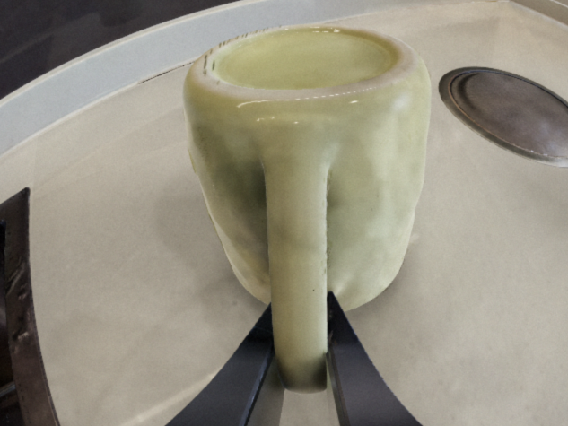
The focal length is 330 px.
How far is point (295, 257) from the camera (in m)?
0.074
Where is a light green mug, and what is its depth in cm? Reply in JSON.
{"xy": [336, 207], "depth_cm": 8.8}
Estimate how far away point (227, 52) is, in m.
0.105
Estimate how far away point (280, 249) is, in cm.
7.4
